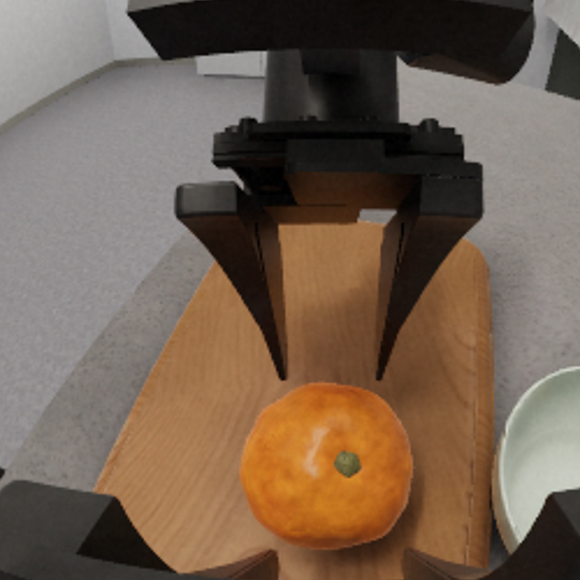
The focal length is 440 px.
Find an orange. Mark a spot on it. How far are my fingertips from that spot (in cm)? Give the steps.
Where the fingertips would meet: at (340, 558), depth ≈ 14.1 cm
Orange: at (351, 453), depth ≈ 15.1 cm
Ahead = object depth - fingertip depth = 15.1 - 14.1 = 1.0 cm
Right of the fingertips ≈ 0.4 cm
Down from the fingertips ≈ -3.9 cm
Distance = √(ahead² + right² + down²) = √(1.0² + 0.4² + (-3.9)²) = 4.0 cm
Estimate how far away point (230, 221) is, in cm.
12.9
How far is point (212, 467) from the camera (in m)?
0.218
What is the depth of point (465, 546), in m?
0.192
